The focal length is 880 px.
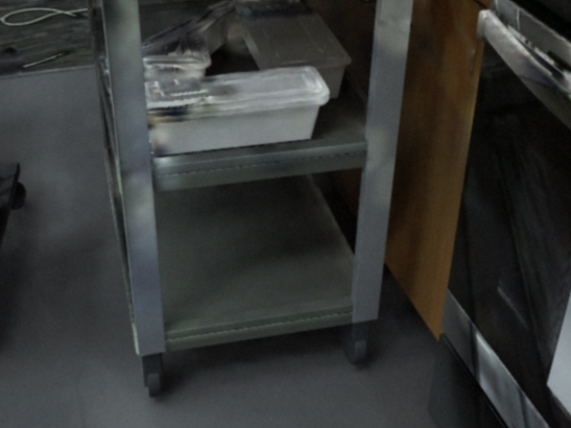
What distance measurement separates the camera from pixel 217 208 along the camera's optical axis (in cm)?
181.1

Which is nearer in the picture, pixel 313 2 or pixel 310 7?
pixel 310 7

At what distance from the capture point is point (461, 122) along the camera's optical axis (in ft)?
4.519

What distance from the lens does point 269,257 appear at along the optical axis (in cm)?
168.1

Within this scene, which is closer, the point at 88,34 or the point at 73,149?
the point at 73,149

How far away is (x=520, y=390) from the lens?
1.190 m

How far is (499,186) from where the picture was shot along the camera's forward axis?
3.772ft

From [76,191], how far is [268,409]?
83.2 centimetres

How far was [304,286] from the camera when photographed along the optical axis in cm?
161.2

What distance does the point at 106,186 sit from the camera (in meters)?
2.137

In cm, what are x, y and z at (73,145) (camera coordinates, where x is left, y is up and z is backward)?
(55.9, 18.0, -229.0)

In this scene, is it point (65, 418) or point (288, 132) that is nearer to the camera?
point (288, 132)

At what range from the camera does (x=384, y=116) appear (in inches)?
52.35

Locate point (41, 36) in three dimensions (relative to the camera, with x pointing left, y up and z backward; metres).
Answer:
(0.802, 0.585, -2.846)

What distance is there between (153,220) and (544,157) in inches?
23.10

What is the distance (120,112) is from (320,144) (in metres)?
0.316

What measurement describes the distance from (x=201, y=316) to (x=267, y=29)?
52.2cm
